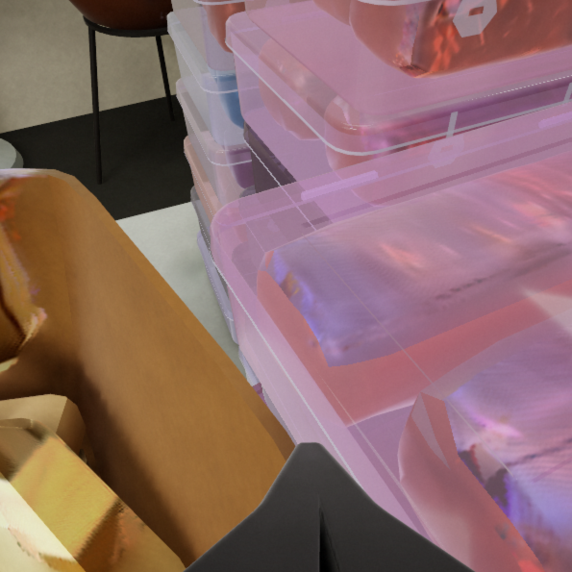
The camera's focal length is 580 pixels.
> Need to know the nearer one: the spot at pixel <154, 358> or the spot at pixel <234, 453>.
The spot at pixel <234, 453>
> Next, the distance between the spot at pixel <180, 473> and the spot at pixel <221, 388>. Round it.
3 inches
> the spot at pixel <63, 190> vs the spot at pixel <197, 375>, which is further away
The spot at pixel <63, 190>
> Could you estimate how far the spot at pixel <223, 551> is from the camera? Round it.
2 inches
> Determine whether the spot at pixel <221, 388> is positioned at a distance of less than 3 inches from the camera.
No
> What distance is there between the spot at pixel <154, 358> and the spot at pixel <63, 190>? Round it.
3 inches
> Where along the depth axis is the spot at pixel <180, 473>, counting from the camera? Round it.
9 inches
